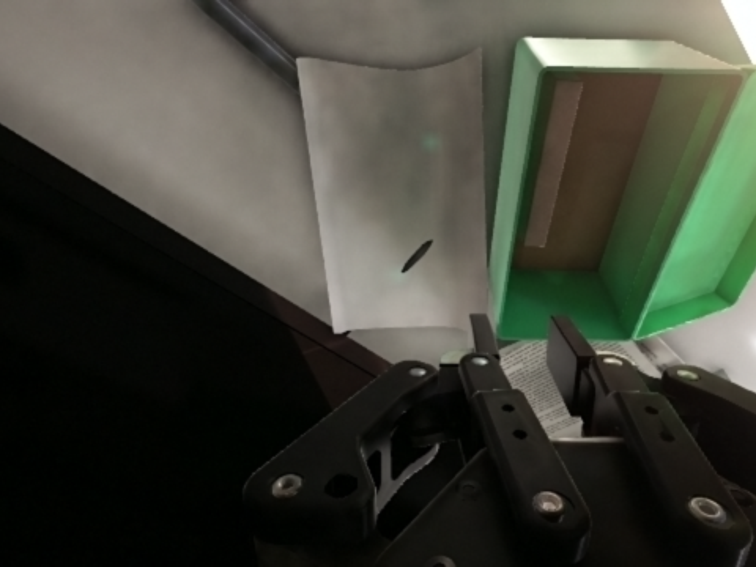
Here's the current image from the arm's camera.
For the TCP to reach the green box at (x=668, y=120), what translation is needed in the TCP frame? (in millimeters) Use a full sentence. In the end effector's own frame, reaching the green box takes a move of 77 mm to the right, 84 mm up and 63 mm forward.
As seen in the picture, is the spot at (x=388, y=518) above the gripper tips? No.
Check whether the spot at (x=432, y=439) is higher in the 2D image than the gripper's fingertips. No.
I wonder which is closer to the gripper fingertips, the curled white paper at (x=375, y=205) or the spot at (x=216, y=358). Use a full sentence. Among the curled white paper and the spot at (x=216, y=358), the end effector's fingertips are closer to the curled white paper.
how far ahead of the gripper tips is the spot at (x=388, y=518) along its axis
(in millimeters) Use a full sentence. The approach-axis offset between the TCP and the spot at (x=388, y=518) is 17 mm.
